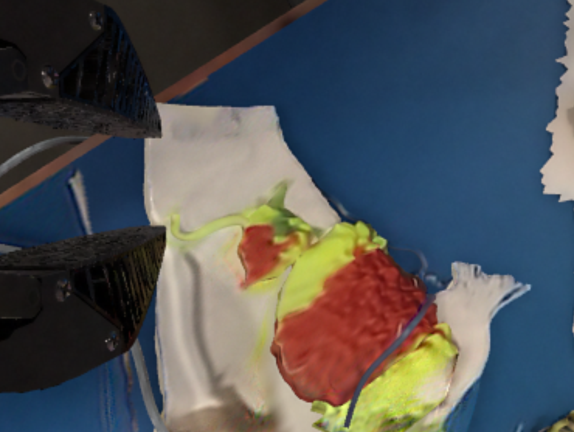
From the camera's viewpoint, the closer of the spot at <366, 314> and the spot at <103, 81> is the spot at <103, 81>.
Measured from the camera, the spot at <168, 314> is 0.28 m away.
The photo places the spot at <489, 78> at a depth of 0.24 m.
